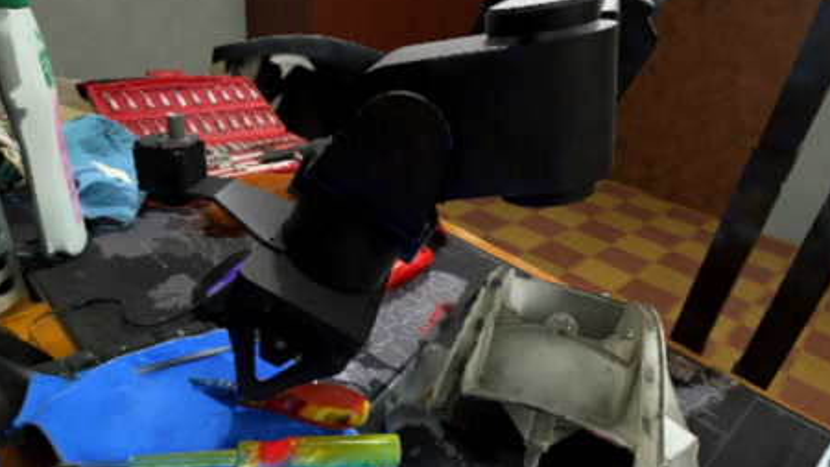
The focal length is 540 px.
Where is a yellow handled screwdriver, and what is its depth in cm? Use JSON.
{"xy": [367, 447], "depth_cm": 30.1}
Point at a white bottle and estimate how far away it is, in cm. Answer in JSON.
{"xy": [52, 227], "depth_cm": 49.0}
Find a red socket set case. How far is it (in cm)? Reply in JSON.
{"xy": [233, 109], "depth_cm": 81.4}
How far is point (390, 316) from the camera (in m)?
0.49
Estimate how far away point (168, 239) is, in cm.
56.6
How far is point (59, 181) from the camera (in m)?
0.48
